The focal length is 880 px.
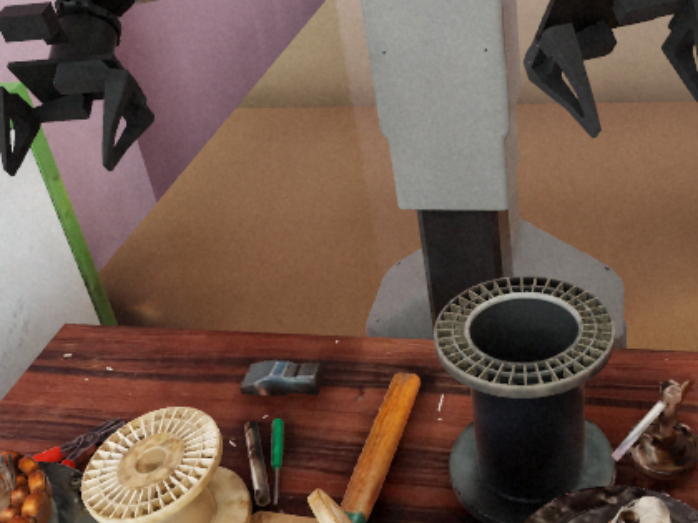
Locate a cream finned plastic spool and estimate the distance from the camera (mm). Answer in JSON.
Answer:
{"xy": [140, 492], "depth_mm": 787}

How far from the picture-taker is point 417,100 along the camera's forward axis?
1.17 metres

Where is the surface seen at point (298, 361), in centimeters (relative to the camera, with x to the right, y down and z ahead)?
(-5.3, 11.2, 103.4)

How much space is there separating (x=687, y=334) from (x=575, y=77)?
63.75 inches

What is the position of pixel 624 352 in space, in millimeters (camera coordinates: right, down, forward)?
(305, 100, 950)

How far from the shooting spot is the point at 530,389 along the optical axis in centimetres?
69.0

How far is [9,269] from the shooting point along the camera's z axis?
1630 mm

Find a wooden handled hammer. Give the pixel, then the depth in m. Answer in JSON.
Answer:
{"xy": [368, 480], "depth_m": 0.836}

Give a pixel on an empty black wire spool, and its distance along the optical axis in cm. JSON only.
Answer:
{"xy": [532, 409], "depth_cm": 73.6}

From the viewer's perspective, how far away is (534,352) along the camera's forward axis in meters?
0.83

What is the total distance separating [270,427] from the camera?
95.6 cm

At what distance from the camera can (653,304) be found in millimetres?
2141

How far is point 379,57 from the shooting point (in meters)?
1.14

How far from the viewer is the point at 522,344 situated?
2.701 feet
